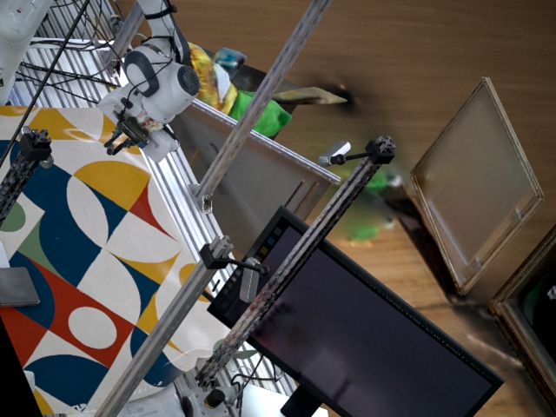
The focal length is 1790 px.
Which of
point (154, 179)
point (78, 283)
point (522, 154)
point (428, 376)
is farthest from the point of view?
point (522, 154)

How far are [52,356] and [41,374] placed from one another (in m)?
0.065

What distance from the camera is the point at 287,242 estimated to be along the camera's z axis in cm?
395.4

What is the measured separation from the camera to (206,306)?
172.82 inches

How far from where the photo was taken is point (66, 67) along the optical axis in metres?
4.744

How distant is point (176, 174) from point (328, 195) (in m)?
1.512

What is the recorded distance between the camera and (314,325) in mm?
4029

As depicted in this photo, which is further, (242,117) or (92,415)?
(242,117)

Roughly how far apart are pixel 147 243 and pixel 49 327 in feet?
1.410

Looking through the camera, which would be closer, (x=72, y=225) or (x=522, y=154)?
(x=72, y=225)

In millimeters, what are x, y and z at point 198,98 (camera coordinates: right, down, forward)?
(-231, -319, 5207)

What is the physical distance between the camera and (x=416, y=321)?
153.76 inches

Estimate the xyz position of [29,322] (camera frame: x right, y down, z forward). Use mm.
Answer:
(-566, 261, 4092)

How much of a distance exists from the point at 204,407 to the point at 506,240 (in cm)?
198.3

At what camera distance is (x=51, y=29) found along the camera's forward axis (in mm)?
4887

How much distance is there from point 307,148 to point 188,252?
1.801m

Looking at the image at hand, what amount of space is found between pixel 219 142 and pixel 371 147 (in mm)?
1387

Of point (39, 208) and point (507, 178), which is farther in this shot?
point (507, 178)

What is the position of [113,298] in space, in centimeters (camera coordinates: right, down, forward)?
(-39.1, 21.4, 426.3)

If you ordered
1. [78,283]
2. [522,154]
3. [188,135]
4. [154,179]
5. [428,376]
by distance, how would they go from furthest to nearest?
[522,154], [188,135], [154,179], [78,283], [428,376]

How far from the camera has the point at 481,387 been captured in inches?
154.07

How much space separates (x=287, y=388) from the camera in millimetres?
4339

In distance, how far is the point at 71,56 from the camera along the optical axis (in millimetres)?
4784
